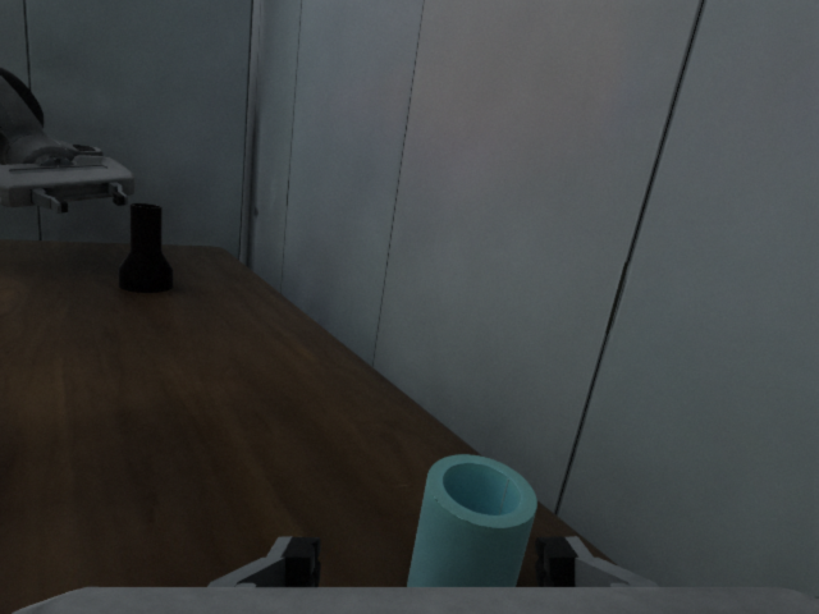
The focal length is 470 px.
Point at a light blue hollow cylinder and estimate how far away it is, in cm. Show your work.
Pixel: (479, 536)
Edge pixels: (419, 516), (528, 537)
Size in pixels = sqrt((528 - 419)^2 + (537 - 516)^2) = 111 px
True size: about 6.1 cm
Distance from the camera = focal length * true size / size in pixels = 470 * 6.1 / 111 = 25.8 cm
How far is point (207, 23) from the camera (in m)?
1.011
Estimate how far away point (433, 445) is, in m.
0.447
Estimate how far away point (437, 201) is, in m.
0.621
